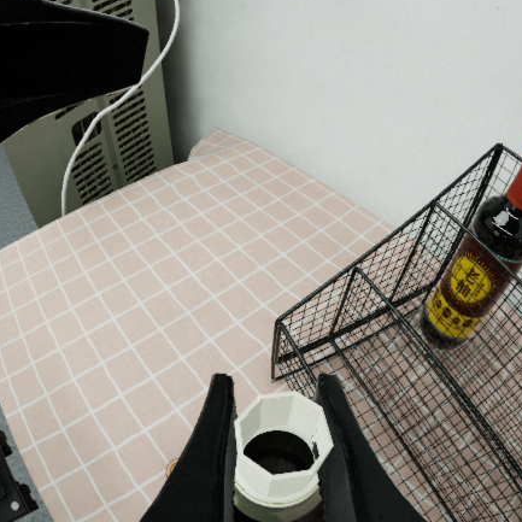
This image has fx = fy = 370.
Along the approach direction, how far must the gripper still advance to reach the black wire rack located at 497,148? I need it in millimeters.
206 mm
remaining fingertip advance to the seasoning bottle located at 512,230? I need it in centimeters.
12.9 cm
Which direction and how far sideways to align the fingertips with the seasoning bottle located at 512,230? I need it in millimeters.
192 mm right
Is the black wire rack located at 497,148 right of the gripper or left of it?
right
